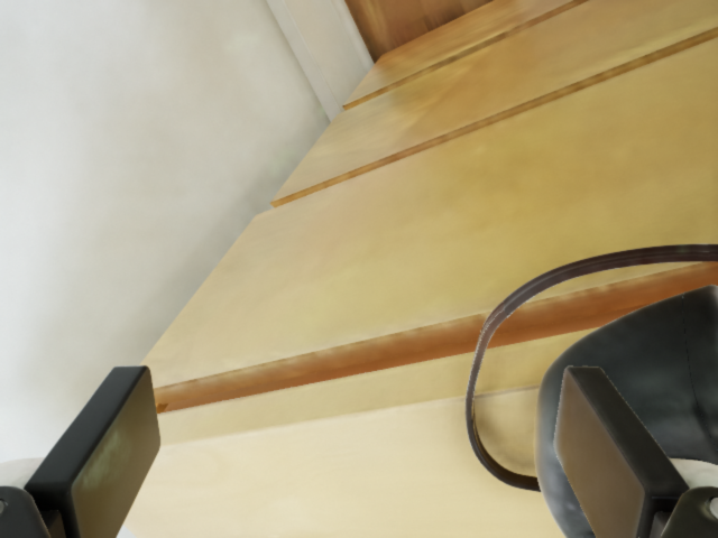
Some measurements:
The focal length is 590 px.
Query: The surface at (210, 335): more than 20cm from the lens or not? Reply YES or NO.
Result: YES
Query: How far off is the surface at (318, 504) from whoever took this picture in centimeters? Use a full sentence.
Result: Relative to the camera, the surface at (318, 504) sits at a depth of 25.2cm.
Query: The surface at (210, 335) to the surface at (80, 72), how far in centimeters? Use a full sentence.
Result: As the crow flies, the surface at (210, 335) to the surface at (80, 72) is 25.9cm.
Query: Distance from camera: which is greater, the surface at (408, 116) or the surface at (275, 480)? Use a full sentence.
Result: Between the surface at (275, 480) and the surface at (408, 116), the one that lies farther from the camera is the surface at (408, 116).
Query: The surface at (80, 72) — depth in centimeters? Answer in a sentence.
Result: The camera's distance to the surface at (80, 72) comes out to 45.2cm.
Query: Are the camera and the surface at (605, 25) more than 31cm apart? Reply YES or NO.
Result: YES
